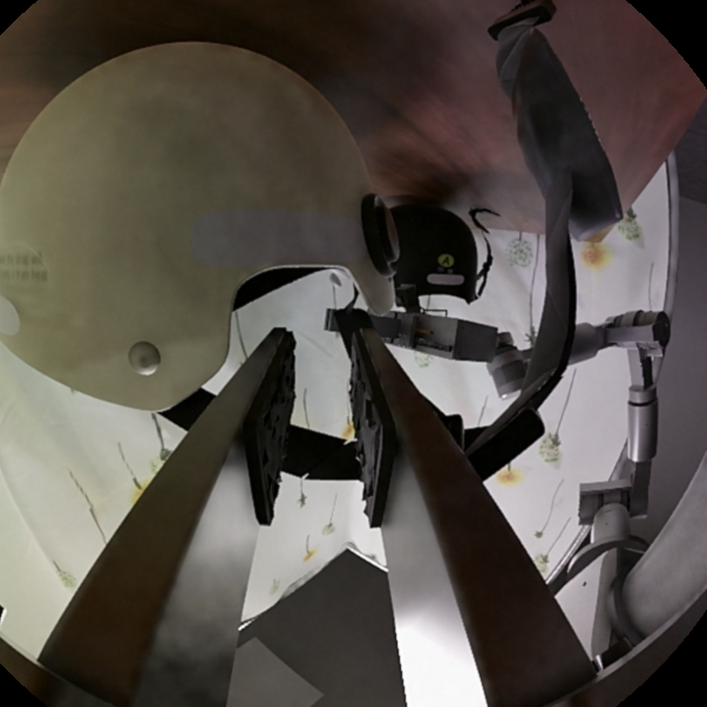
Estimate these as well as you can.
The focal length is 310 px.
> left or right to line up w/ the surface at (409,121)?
Right
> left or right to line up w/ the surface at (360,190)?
Right
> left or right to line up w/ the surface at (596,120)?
Right
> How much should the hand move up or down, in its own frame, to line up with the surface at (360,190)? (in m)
0.060 m up
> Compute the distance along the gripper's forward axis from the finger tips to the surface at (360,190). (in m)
0.051 m
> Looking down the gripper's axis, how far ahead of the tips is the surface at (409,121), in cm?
15.1 cm
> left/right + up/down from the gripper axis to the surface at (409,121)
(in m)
0.065 m right, then 0.141 m up
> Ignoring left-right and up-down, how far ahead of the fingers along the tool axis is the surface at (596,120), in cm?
6.1 cm
